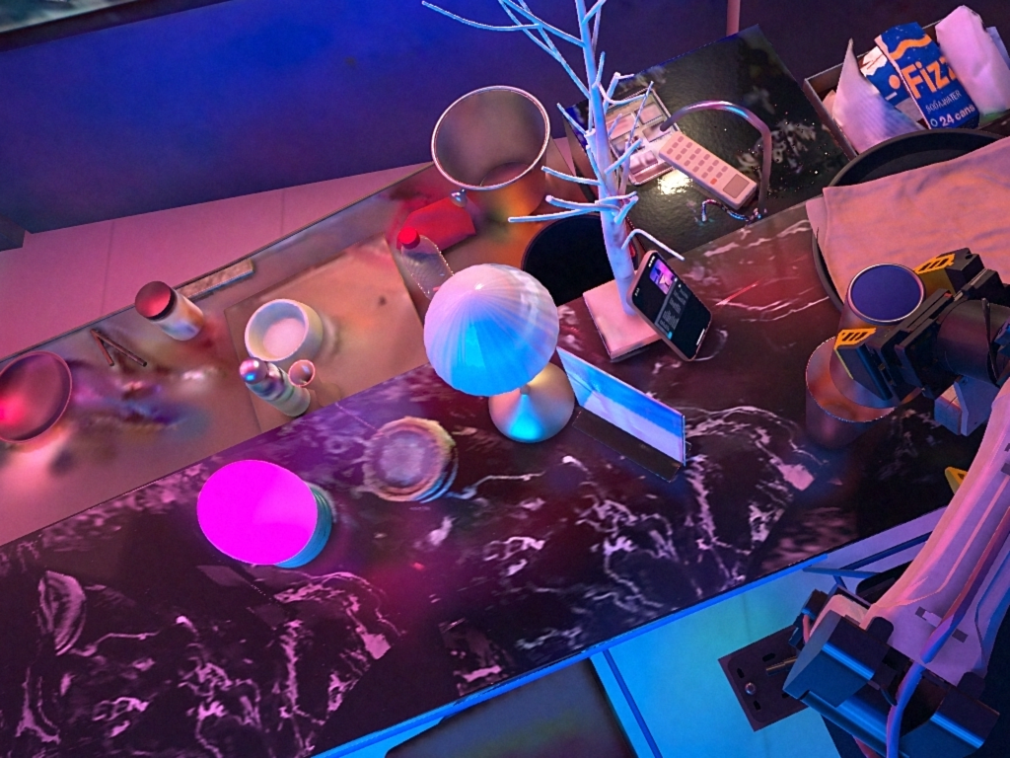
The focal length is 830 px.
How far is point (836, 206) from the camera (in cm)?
105.9
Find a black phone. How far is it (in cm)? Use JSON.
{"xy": [676, 314], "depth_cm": 100.8}
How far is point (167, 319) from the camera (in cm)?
144.6
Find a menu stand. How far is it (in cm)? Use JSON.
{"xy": [617, 407], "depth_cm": 93.8}
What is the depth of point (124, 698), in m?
1.056
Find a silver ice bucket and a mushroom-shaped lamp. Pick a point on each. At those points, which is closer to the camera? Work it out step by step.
Silver ice bucket: pixel (499, 172), depth ≈ 150.1 cm
Mushroom-shaped lamp: pixel (493, 352), depth ≈ 80.4 cm
Compare the depths: 80.4 < 150.1
Answer: mushroom-shaped lamp
